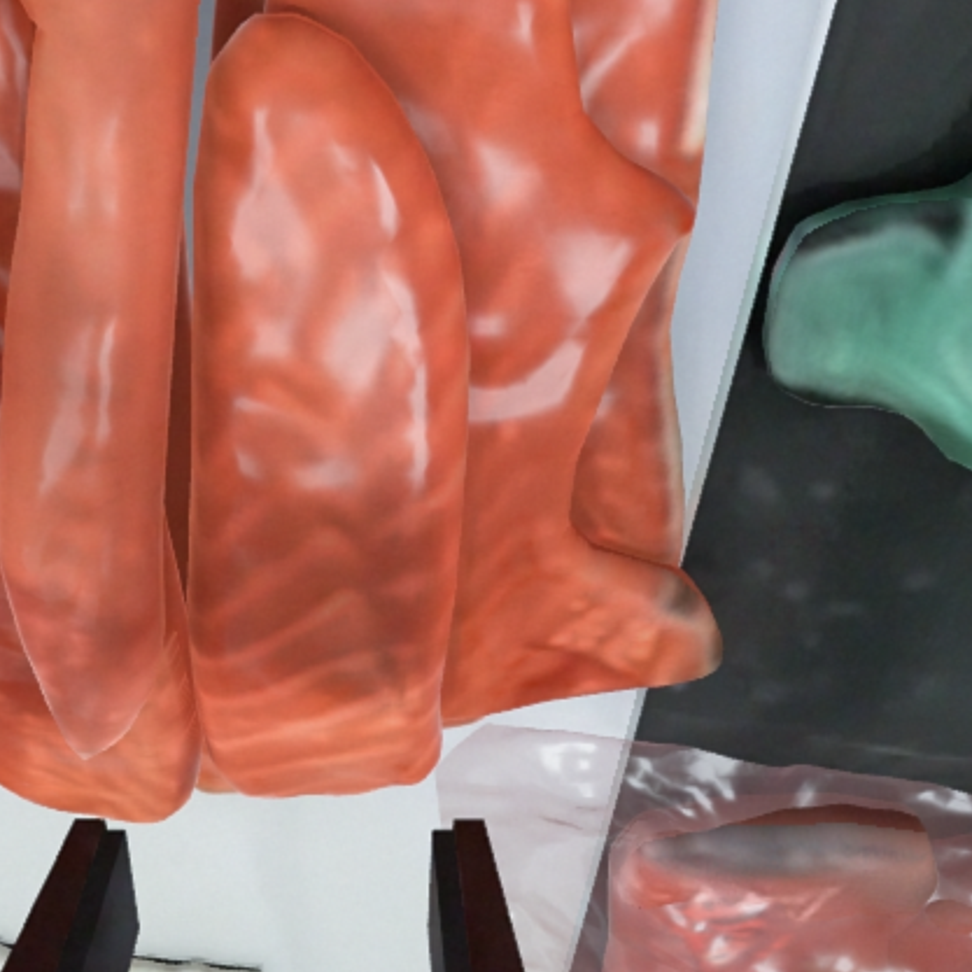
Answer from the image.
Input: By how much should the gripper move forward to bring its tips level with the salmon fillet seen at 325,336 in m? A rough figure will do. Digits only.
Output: 0.03
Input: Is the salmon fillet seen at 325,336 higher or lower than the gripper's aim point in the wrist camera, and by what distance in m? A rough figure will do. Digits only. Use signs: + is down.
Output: -0.07
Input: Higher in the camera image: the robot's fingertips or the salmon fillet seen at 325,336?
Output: the salmon fillet seen at 325,336
